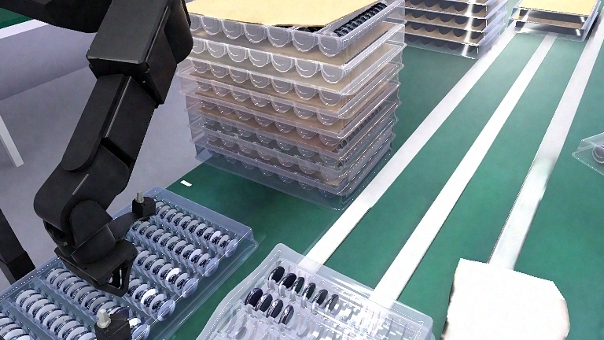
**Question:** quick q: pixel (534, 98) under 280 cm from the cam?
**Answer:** Yes

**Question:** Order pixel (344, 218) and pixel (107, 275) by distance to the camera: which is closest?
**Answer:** pixel (107, 275)

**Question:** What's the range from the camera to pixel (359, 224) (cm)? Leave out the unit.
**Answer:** 89.0

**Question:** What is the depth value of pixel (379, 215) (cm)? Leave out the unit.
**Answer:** 91.1

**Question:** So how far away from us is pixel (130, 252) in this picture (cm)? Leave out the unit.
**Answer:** 60.2

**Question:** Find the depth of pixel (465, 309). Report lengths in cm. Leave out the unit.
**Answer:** 71.5

